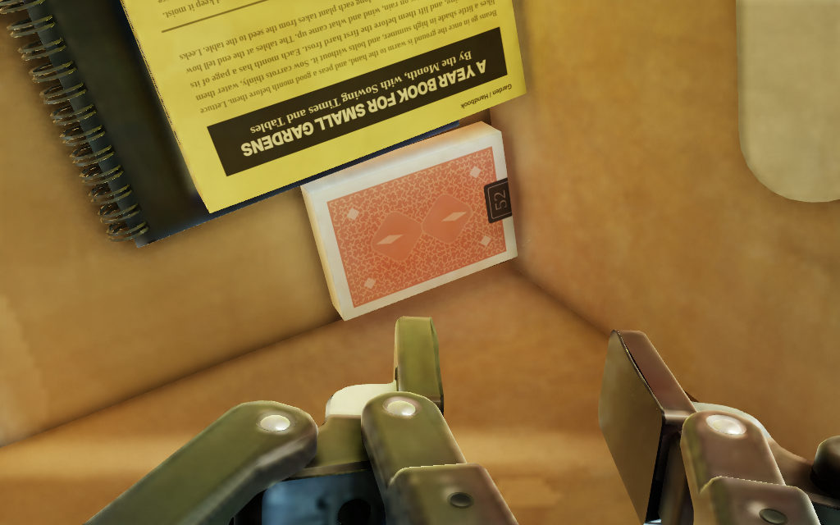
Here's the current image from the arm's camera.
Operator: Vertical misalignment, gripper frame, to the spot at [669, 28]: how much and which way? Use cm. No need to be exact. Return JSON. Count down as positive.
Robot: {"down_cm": -6}
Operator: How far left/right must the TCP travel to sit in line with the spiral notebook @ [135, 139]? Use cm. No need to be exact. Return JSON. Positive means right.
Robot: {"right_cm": -13}
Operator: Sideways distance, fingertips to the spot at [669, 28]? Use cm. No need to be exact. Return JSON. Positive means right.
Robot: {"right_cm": 6}
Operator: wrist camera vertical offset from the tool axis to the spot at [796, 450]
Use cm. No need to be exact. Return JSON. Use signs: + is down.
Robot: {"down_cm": 6}
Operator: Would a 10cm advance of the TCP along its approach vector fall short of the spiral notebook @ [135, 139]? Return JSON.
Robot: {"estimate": true}
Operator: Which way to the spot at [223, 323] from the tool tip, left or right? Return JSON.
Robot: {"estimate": "left"}
